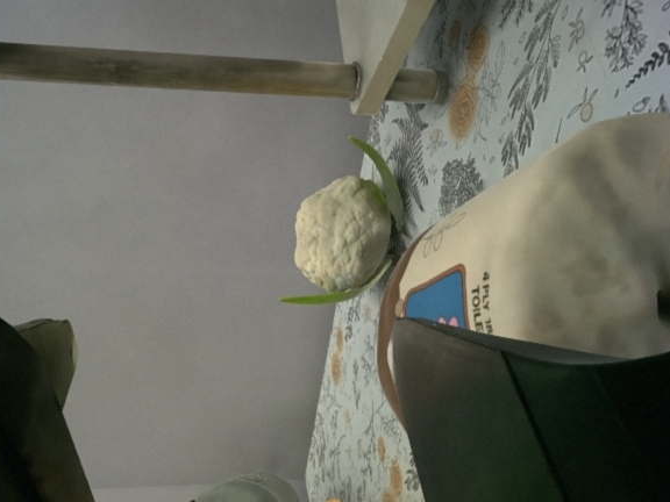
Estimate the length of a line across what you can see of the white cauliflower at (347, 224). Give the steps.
True span ≈ 8.9 cm
Opposite edges: (296, 214), (389, 234)
Span in pixels = √((389 - 296)² + (234 - 214)²) = 95 px
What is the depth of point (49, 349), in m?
0.12
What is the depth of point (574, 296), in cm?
16.2
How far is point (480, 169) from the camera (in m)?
0.39
